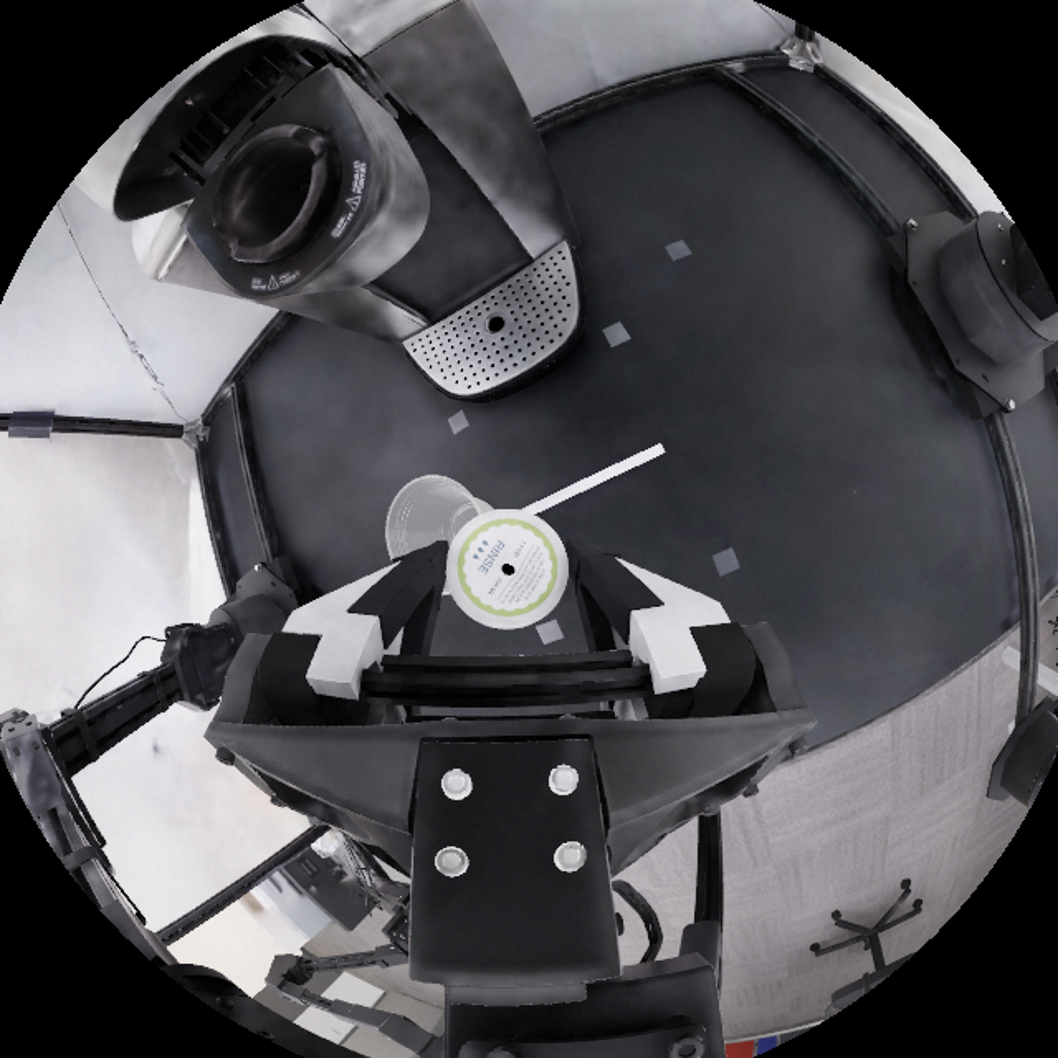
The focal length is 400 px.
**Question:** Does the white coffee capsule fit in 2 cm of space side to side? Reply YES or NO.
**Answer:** NO

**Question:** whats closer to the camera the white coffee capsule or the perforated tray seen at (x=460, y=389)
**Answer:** the white coffee capsule

